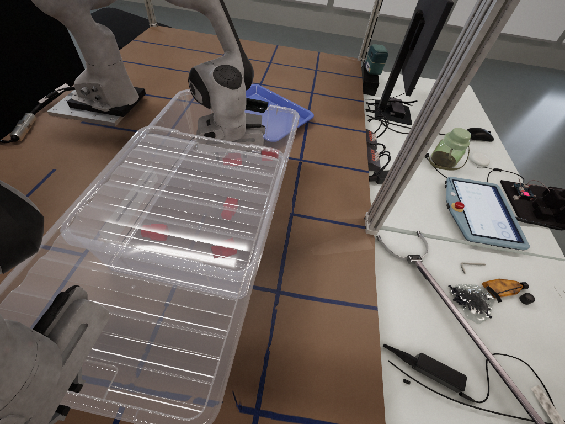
(1) In this picture, how far from the camera is the long thin bar at (x=464, y=324)?
Solution: 71.2 centimeters
(2) how far behind the power brick at (x=453, y=382), depth-wise, is the dark green container at (x=373, y=55)?
Solution: 79.5 centimeters
(3) The green flask at (x=452, y=148) is how far from the camera?
Solution: 108.5 centimeters
(4) ok so the teach pendant at (x=472, y=215) and the mouse at (x=481, y=134), which one is further away from the camera in this shot
Solution: the mouse
(5) Straight-line distance, the long thin bar at (x=464, y=324) to the green flask at (x=452, y=148)?
Solution: 67.5 centimeters
